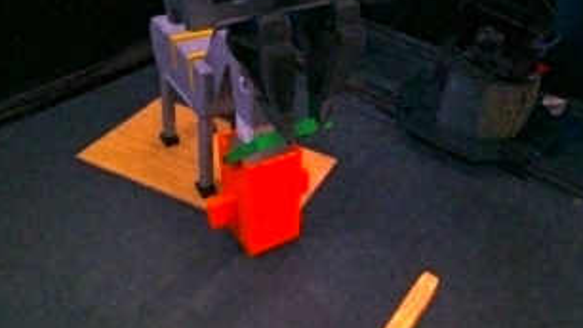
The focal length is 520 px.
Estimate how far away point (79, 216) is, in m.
0.507
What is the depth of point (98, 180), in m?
0.548
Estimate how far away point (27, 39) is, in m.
0.600
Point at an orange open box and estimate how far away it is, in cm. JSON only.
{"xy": [269, 166], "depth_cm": 42.7}
